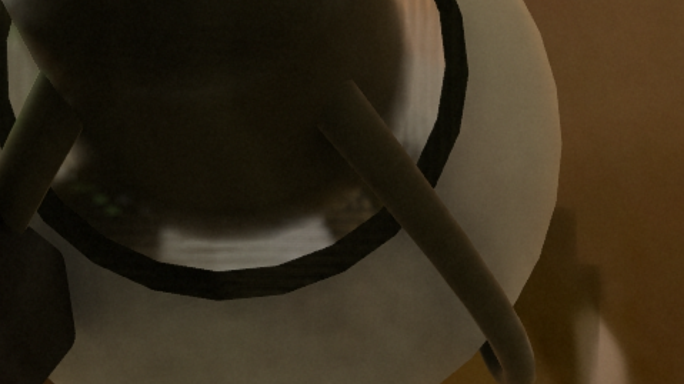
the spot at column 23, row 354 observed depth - 7.2 centimetres
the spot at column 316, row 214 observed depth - 7.3 centimetres
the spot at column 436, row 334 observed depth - 9.5 centimetres
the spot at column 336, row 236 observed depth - 7.5 centimetres
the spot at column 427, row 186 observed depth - 6.8 centimetres
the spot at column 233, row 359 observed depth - 8.5 centimetres
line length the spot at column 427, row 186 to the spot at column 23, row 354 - 4.4 centimetres
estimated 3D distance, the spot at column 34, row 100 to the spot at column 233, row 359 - 4.0 centimetres
